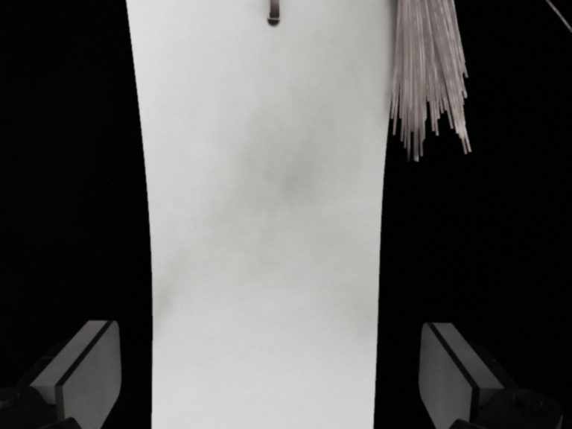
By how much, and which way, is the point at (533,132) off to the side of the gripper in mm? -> right by 74 mm
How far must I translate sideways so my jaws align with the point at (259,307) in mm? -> left by 3 mm
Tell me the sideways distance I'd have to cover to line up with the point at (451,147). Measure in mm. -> right by 51 mm
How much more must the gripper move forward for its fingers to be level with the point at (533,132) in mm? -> 11 mm
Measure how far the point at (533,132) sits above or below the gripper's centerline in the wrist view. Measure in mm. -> up by 59 mm
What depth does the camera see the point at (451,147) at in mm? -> 150 mm
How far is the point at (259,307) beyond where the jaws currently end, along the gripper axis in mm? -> 7 mm
